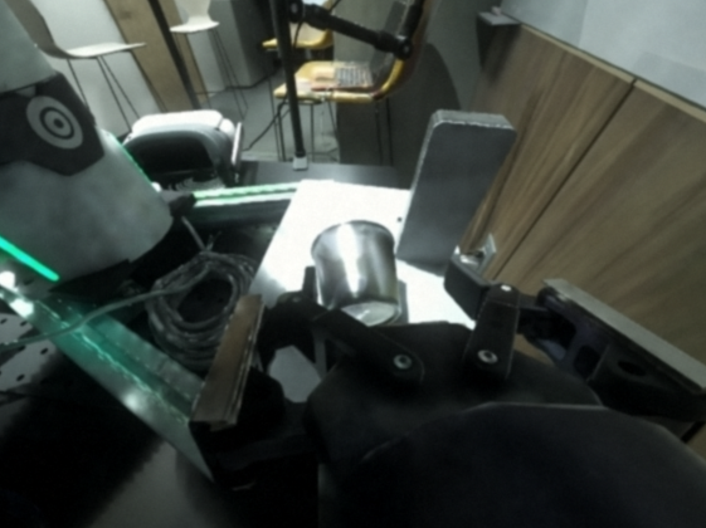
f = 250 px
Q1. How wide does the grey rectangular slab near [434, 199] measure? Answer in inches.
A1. I'd put it at 2.2 in.

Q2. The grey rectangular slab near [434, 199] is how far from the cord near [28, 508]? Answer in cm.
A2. 37.3 cm

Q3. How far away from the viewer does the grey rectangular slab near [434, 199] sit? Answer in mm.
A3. I'd say 195 mm.

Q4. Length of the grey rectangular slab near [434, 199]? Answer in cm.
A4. Best guess, 12.8 cm.

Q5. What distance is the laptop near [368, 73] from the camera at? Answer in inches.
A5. Maybe 36.2 in.

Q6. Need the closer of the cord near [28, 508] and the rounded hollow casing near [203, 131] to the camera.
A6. The cord sits closer.

